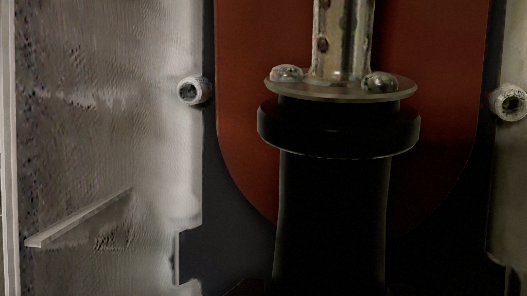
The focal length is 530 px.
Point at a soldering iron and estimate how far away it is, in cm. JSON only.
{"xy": [335, 187], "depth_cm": 8.1}
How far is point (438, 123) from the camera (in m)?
0.11
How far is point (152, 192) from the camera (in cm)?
12.4
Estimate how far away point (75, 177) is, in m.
0.10
